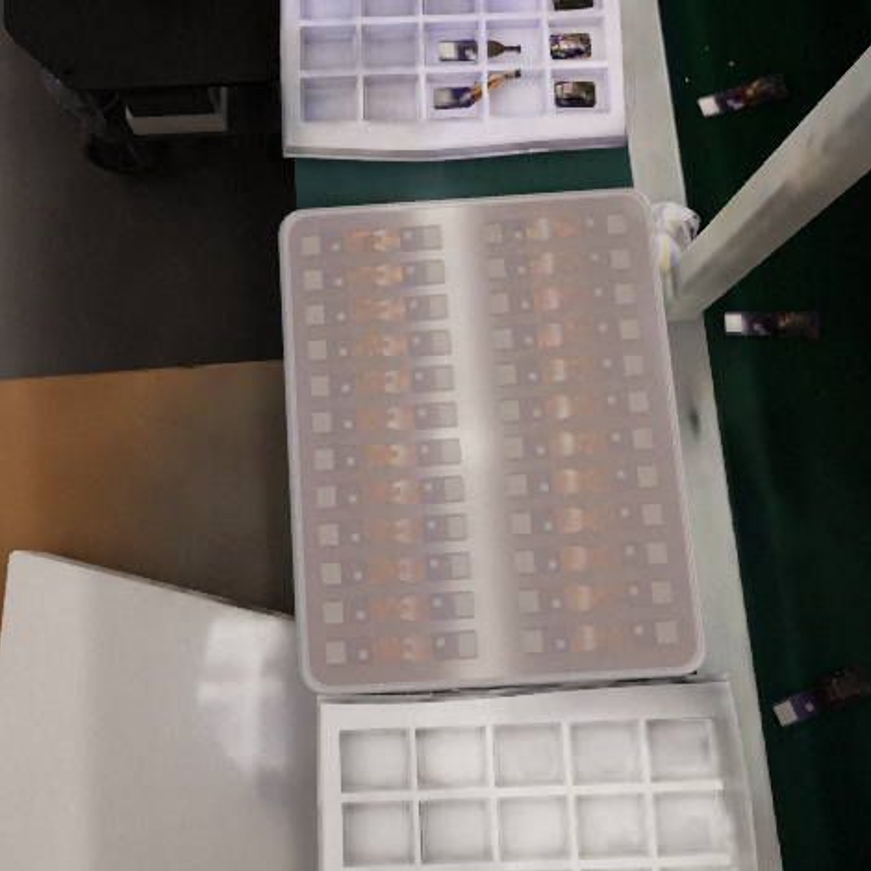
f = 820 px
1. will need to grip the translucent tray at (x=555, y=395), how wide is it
about 315 mm
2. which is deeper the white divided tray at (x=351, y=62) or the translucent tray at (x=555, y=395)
the white divided tray
